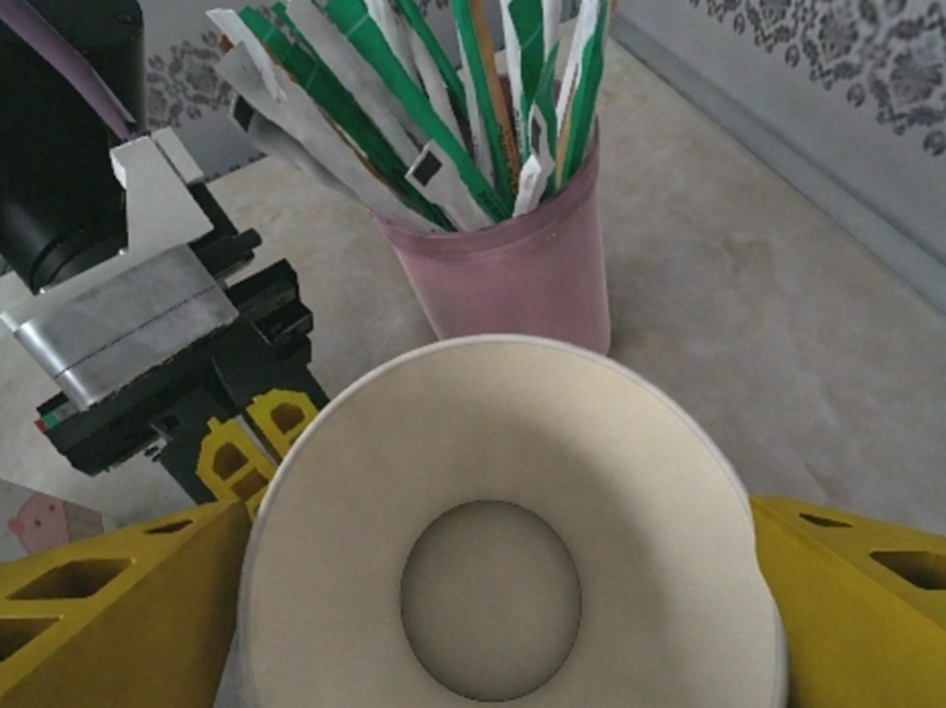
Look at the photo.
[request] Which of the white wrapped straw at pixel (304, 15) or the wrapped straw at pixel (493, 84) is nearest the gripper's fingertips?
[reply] The white wrapped straw.
